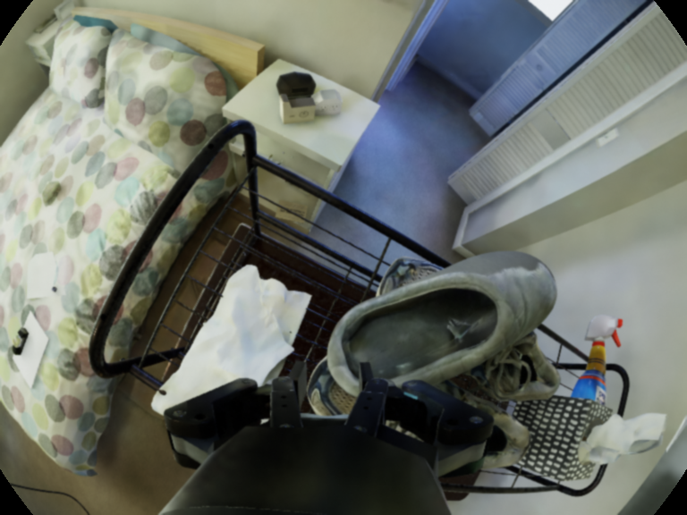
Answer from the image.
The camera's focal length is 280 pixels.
### Tell me which of the grey slipper at (x=406, y=342) and the flat white rectangular sheet at (x=41, y=342) is more distant from the lens.
Options: the grey slipper | the flat white rectangular sheet
the flat white rectangular sheet

### From the camera, how far is the white paper sheet at (x=37, y=266)?
Options: 16.1 inches | 42.6 inches | 26.2 inches | 9.9 inches
26.2 inches

### Which is farther from the spot the photo was taken from, the spot at (x=375, y=465) or the spot at (x=57, y=170)?
Options: the spot at (x=375, y=465) | the spot at (x=57, y=170)
the spot at (x=57, y=170)

### Give the depth of the spot at (x=263, y=398) relative to the camera.
Options: 23.7 inches | 11.0 inches | 5.1 inches
5.1 inches

### Under 70 inches from the camera, the spot at (x=198, y=214)?
Options: No | Yes
Yes

### depth of the spot at (x=237, y=369)
Options: 5.5 inches | 9.2 inches
9.2 inches

### What's the depth to the spot at (x=109, y=226)?
Options: 47.6 inches | 32.2 inches
32.2 inches

